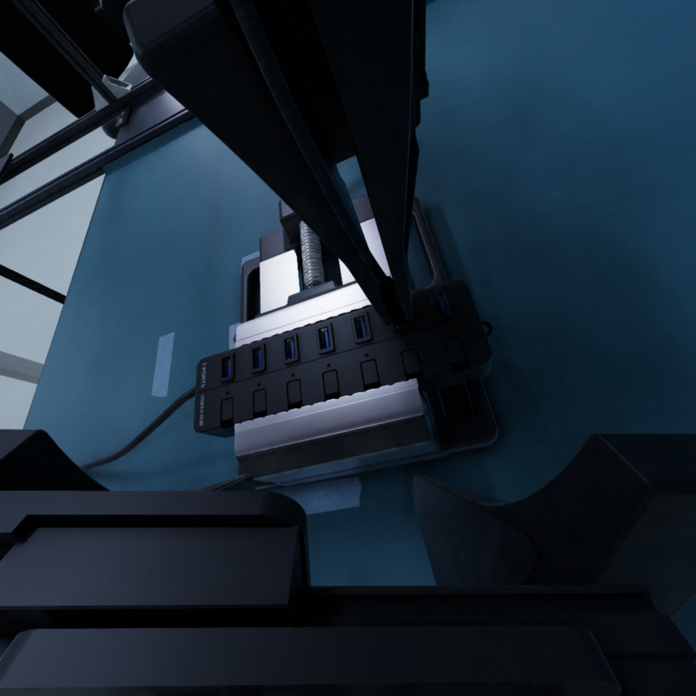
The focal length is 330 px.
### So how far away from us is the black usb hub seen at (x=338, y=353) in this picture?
17.3 cm.

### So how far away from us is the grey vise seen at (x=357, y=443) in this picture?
15.7 cm.

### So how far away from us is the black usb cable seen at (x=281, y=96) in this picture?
7.1 cm.

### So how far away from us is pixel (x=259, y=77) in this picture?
7.4 cm.

